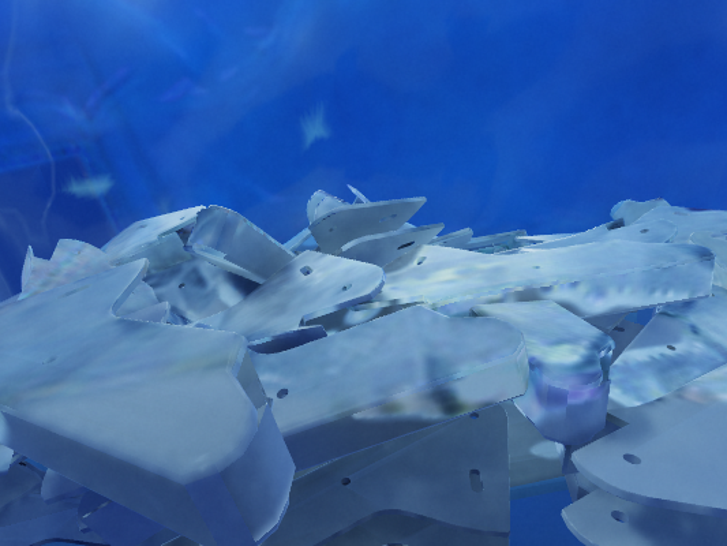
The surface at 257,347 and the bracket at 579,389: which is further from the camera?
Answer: The surface at 257,347
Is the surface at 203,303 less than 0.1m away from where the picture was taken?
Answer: Nope
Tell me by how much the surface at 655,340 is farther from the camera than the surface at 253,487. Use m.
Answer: 0.152m
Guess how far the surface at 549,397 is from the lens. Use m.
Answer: 0.142m
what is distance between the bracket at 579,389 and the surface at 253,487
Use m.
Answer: 0.093m
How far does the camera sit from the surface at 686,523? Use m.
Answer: 0.137m
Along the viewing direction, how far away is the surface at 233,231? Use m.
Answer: 0.213m
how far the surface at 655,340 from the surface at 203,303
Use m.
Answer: 0.211m
